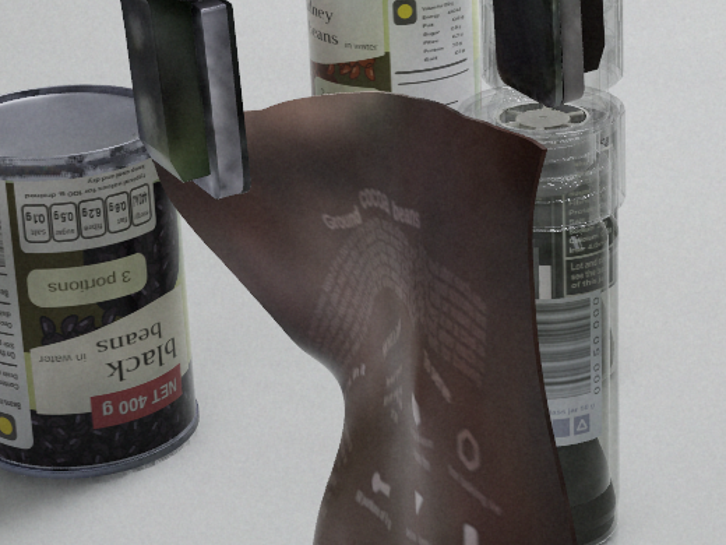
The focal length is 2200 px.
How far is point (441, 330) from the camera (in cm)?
39.8
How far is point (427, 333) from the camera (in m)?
0.41
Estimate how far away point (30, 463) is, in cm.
69.6
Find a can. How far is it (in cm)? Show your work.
Position in the image: (34, 298)
Edges: (50, 86), (92, 476)
Size in pixels = sqrt((92 - 50)^2 + (476 - 86)^2) = 392 px
Real size ≈ 12.8 cm
Depth = focal length * real size / size in pixels = 2200 * 12.8 / 392 = 71.8 cm
